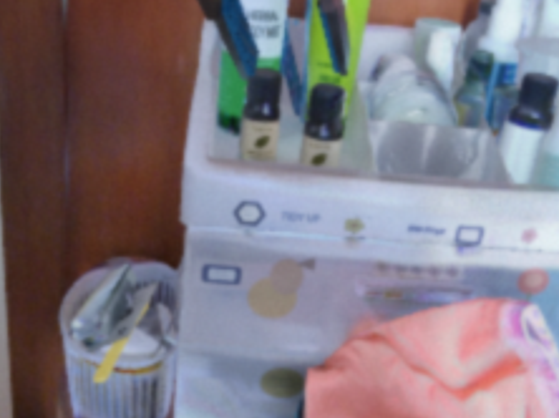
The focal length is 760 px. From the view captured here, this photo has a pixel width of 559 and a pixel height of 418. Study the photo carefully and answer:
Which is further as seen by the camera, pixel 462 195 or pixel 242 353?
pixel 242 353

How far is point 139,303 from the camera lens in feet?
1.959

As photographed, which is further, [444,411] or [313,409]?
[444,411]

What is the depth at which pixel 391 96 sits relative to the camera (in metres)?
0.478

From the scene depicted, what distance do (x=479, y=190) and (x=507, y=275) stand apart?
0.190 feet

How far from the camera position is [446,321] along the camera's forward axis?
43.7 centimetres

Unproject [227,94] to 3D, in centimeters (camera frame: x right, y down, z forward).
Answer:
(-3.4, -7.5, 50.4)

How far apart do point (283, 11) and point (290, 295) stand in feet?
0.596

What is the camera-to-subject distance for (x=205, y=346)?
452mm

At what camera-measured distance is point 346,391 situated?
390mm

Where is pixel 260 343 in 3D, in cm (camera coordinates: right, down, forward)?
(-1.1, 8.0, 45.4)

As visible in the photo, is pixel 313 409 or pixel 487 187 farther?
pixel 487 187

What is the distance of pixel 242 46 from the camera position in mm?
371

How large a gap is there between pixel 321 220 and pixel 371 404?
101 millimetres

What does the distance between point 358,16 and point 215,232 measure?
0.174m

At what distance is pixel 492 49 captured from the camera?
20.04 inches

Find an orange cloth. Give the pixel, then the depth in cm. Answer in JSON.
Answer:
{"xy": [404, 401], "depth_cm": 42.2}

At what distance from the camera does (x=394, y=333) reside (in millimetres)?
443
